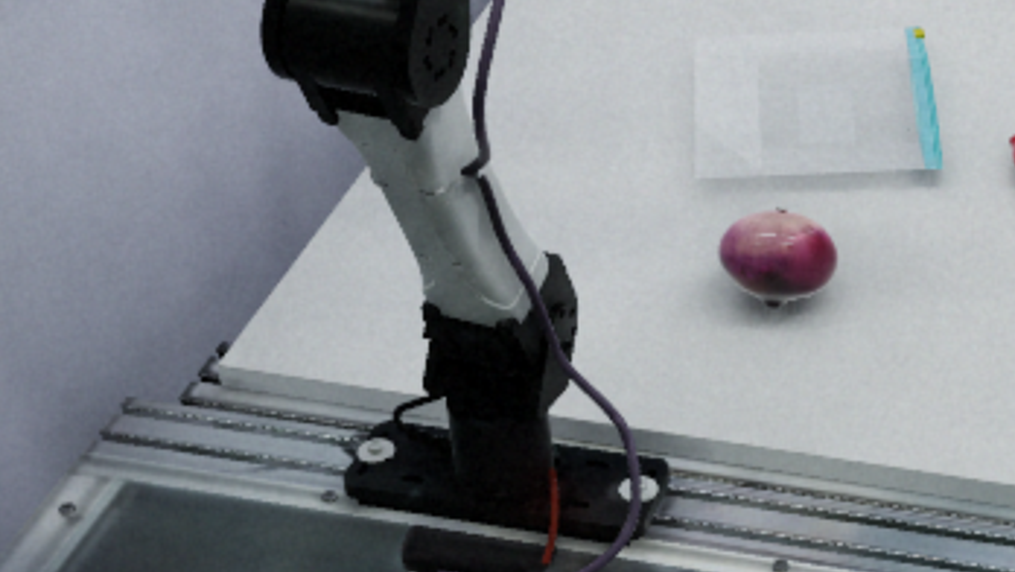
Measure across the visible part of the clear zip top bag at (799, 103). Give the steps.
Physical size: about 18.6 cm
Endpoints: (694, 108), (935, 97)
Size in the image = sqrt((935 - 694)^2 + (108 - 97)^2) = 241 px
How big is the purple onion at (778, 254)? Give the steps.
Physical size: about 7.1 cm
Endpoints: (743, 219), (816, 291)
Size in the image = sqrt((816 - 743)^2 + (291 - 219)^2) = 103 px
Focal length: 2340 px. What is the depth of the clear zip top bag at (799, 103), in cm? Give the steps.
Distance from the camera = focal length * physical size / size in the image = 2340 * 18.6 / 241 = 180.6 cm
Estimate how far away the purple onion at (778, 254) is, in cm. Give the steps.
Distance from the camera = focal length * physical size / size in the image = 2340 * 7.1 / 103 = 161.3 cm
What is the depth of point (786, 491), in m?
1.507
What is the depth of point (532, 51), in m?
1.981
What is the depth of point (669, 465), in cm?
153.5
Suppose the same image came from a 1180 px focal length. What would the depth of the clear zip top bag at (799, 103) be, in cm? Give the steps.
Distance from the camera = focal length * physical size / size in the image = 1180 * 18.6 / 241 = 91.1 cm
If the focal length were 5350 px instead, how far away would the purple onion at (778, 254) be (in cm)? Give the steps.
Distance from the camera = focal length * physical size / size in the image = 5350 * 7.1 / 103 = 368.8 cm
